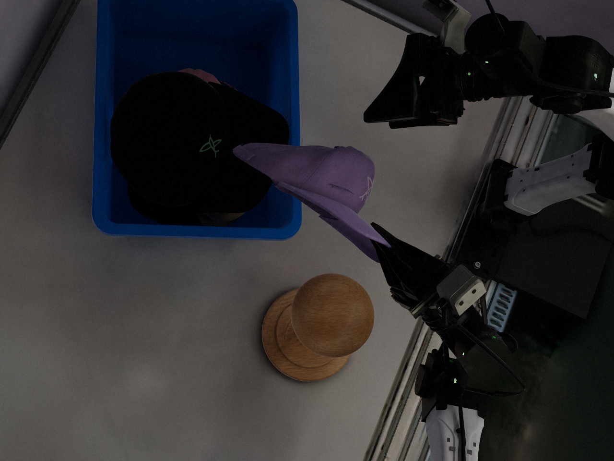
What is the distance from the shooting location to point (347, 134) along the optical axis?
6.266ft

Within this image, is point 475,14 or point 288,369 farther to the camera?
point 475,14

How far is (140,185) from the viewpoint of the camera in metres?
1.704

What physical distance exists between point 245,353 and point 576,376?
21.70 inches

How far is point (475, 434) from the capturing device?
1.406 m

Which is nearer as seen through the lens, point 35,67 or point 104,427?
point 104,427

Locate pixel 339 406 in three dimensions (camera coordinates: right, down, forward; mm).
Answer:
(51, 274, 1796)

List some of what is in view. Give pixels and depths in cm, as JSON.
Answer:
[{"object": "black hat", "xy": [186, 171], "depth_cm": 167.4}, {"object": "wooden hat stand", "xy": [310, 335], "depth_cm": 160.9}, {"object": "purple hat", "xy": [316, 177], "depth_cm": 142.9}]

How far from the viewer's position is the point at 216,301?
5.896ft

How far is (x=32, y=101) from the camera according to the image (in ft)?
5.959

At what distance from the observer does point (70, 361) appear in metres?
1.730

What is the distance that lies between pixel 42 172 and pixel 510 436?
84.9 centimetres

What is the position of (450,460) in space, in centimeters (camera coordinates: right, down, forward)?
(17.1, 27.4, 137.7)

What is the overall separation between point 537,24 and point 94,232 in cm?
79.1

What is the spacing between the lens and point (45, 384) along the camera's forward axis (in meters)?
1.715

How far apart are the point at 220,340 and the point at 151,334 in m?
0.107

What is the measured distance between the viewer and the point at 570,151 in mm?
1994

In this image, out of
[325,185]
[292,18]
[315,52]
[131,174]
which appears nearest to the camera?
[325,185]
